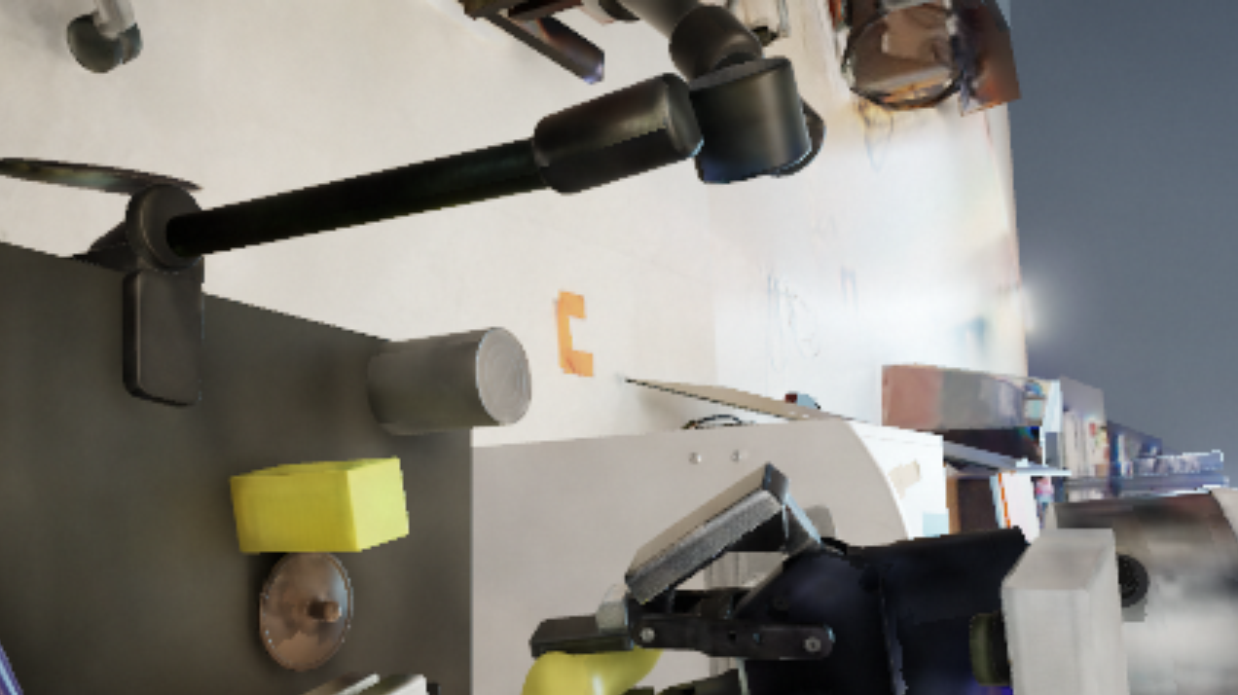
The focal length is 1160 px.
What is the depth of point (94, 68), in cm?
122.6
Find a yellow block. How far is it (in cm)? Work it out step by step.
Pixel: (366, 515)
Endpoints: (233, 513), (405, 502)
Size in pixels = √((405 - 233)² + (513 - 502)²) = 172 px
True size ≈ 6.8 cm
Distance from the camera = focal length × true size / size in pixels = 1160 × 6.8 / 172 = 45.9 cm
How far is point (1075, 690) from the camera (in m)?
0.283
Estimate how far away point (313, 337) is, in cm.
49.0
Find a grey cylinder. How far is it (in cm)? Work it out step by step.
Pixel: (427, 369)
Endpoints: (365, 389), (531, 373)
Size in pixels = √((531 - 365)² + (389 - 373)²) = 167 px
True size ≈ 7.4 cm
Distance from the camera = focal length × true size / size in pixels = 1160 × 7.4 / 167 = 51.4 cm
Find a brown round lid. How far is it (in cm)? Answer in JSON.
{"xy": [305, 608], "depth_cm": 45.8}
